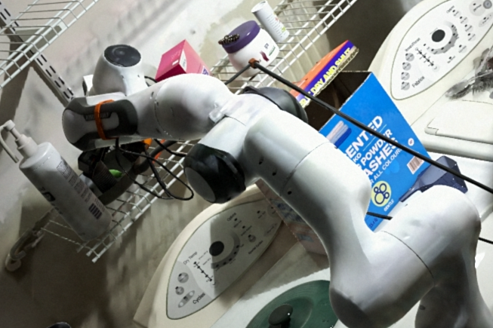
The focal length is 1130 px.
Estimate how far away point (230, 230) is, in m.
2.412
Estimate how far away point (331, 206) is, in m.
1.592
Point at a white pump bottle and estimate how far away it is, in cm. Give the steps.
Location: (72, 203)
Edge pixels: (34, 155), (101, 233)
Span in the image = √((101 - 34)² + (233 - 155)²) = 103 px
Physical span ≈ 21.1 cm
Depth = focal length × physical span / span in the image = 1130 × 21.1 / 103 = 231.5 cm
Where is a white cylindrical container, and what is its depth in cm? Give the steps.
Location: (270, 26)
Edge pixels: (261, 9), (283, 40)
Span in the image = √((283 - 261)² + (40 - 9)²) = 38 px
Physical span ≈ 8.6 cm
Depth = focal length × physical span / span in the image = 1130 × 8.6 / 38 = 255.7 cm
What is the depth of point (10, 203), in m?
2.502
